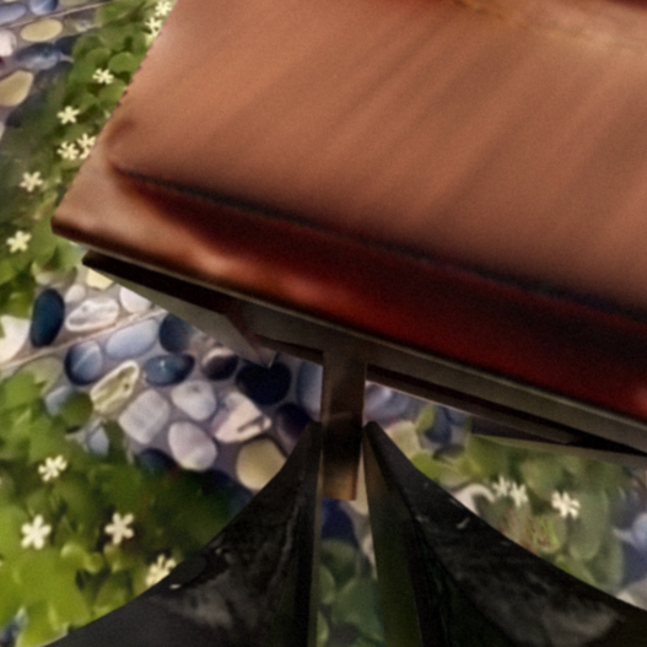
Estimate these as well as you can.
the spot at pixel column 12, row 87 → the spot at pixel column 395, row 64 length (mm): 499
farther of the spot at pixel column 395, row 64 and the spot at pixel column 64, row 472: spot at pixel column 64, row 472
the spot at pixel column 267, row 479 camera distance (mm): 300
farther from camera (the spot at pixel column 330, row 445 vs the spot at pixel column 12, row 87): spot at pixel column 12, row 87
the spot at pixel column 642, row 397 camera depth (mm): 58
